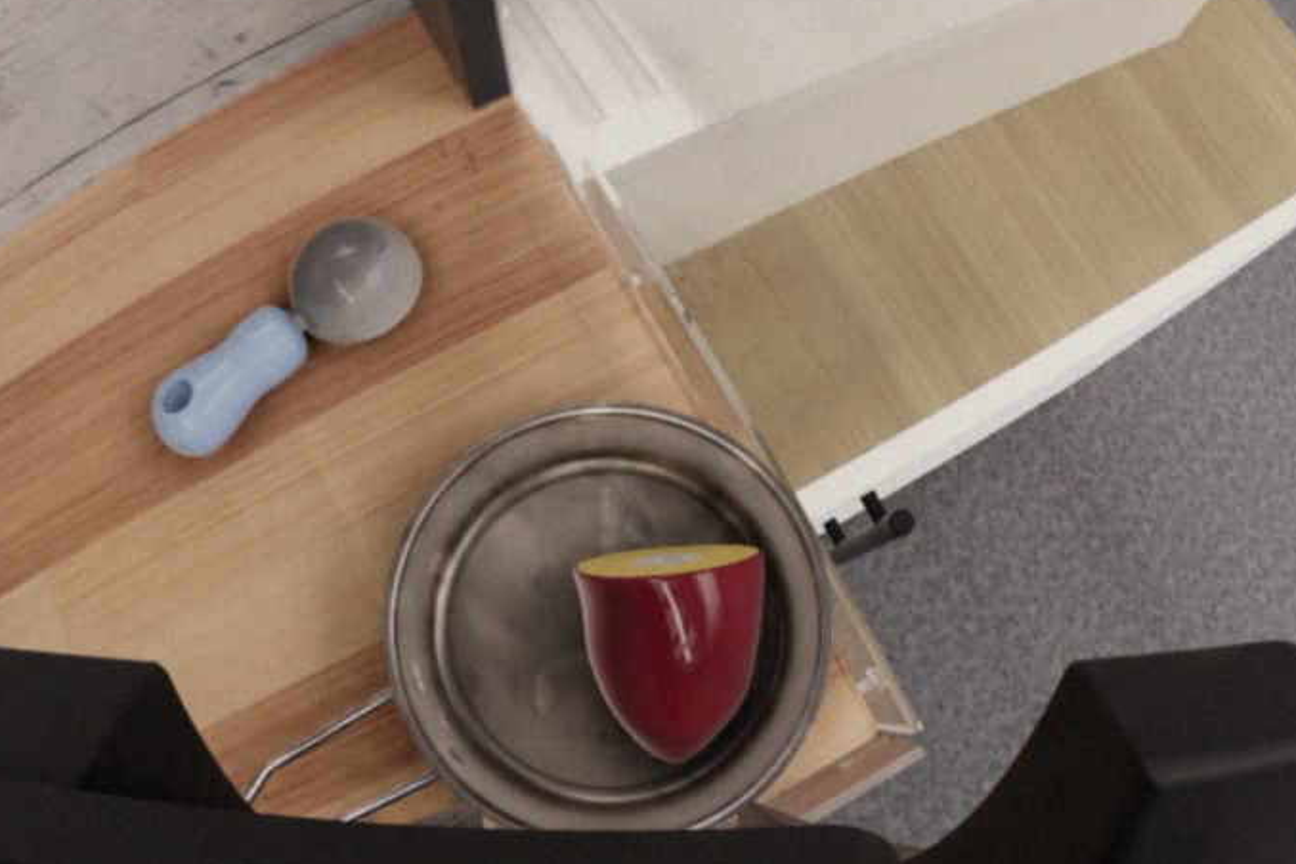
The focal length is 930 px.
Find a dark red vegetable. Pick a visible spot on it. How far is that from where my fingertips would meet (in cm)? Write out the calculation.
Where the fingertips would meet: pixel (610, 823), depth ≈ 15.2 cm
Dark red vegetable: pixel (673, 666), depth ≈ 18.4 cm
Ahead = object depth - fingertip depth = 18.4 - 15.2 = 3.2 cm
Right of the fingertips ≈ 1.3 cm
Down from the fingertips ≈ -2.1 cm
Total distance = √(ahead² + right² + down²) = √(3.2² + 1.3² + (-2.1)²) = 4.0 cm
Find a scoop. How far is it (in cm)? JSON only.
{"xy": [197, 408], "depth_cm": 21.7}
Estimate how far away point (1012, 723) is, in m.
0.78
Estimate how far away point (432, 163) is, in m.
0.25
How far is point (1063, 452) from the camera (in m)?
0.84
